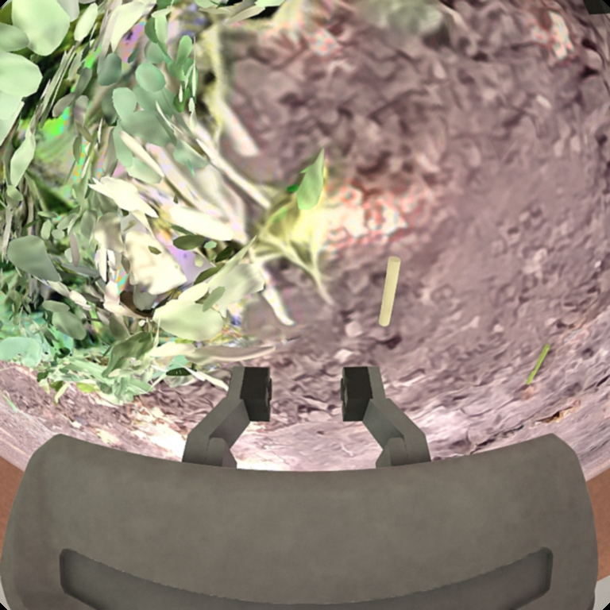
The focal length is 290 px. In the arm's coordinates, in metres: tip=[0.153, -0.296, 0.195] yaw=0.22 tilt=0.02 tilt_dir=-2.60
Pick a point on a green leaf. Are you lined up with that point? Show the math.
Green leaf: at (97, 373)
Where the gripper would land: (308, 252)
Error right in the image ≈ -0.179 m
Error up in the image ≈ -0.076 m
Image right, in the arm's axes = (cos(yaw), sin(yaw)) = (cos(0.22), sin(0.22)) = (0.976, 0.218)
Image up, in the arm's axes = (-sin(yaw), cos(yaw)) = (-0.218, 0.976)
Move = error right · image right + error up · image up = -0.179 · (0.976, 0.218) + (-0.076) · (-0.218, 0.976) = (-0.158, -0.113) m
New position = tip + move = (0.153, -0.296) + (-0.158, -0.113) = (-0.005, -0.409) m
Length of the move = √((-0.158)² + (-0.113)²) = 0.194 m
Lined up (within 0.02 m)? 0.194 ≥ 0.02, so no
